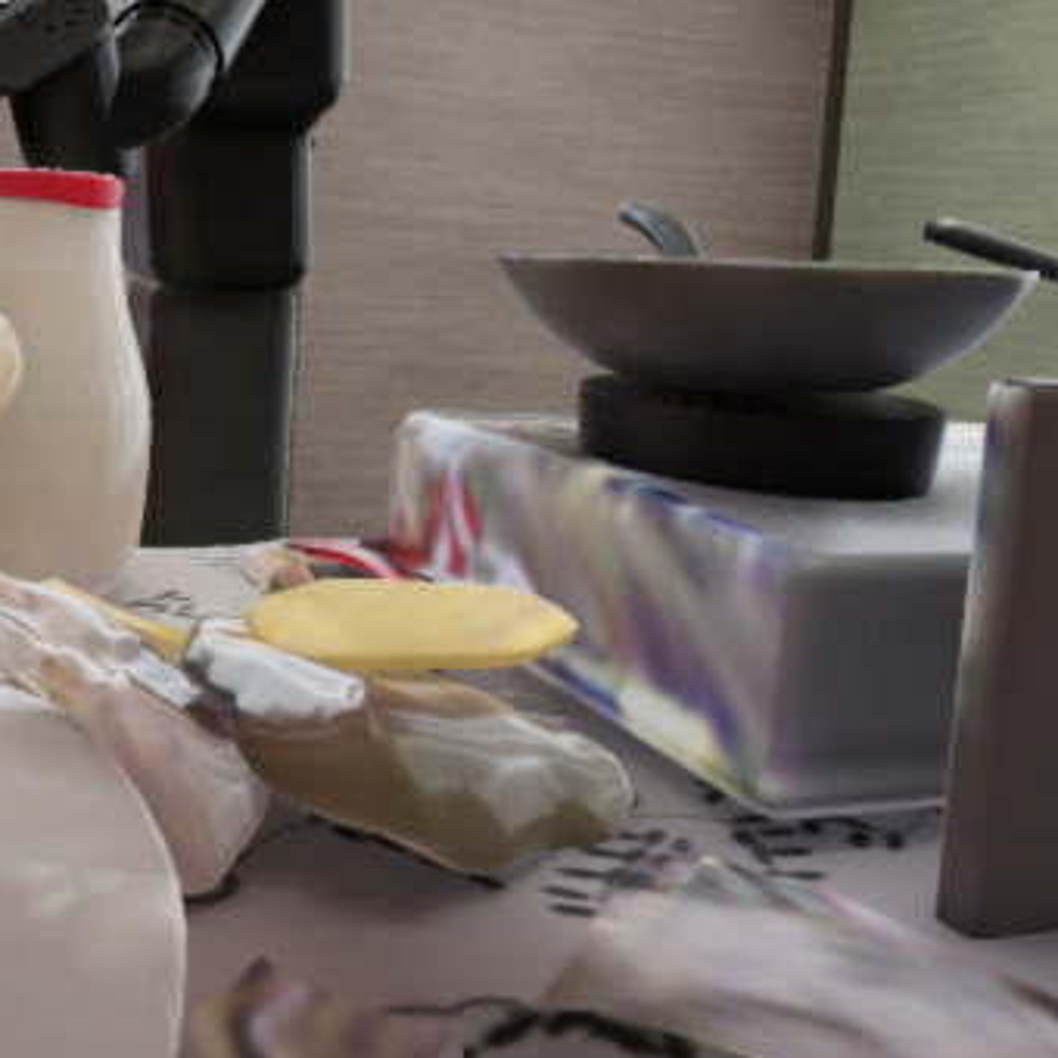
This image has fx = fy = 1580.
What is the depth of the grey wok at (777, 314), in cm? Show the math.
Real size ≈ 21.7 cm
Edges: (501, 265), (973, 350)
Size in pixels = √((973 − 501)² + (350 − 265)²) = 480 px
Depth = focal length × real size ÷ size in pixels = 1580 × 21.7 ÷ 480 = 71.4 cm
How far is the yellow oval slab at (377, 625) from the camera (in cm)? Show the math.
Real size ≈ 13.3 cm
Edges: (245, 625), (578, 625)
Size in pixels = 578 − 245 = 333 px
Depth = focal length × real size ÷ size in pixels = 1580 × 13.3 ÷ 333 = 63.1 cm
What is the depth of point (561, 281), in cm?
71.2
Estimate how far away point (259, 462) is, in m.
1.48
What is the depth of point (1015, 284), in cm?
69.5
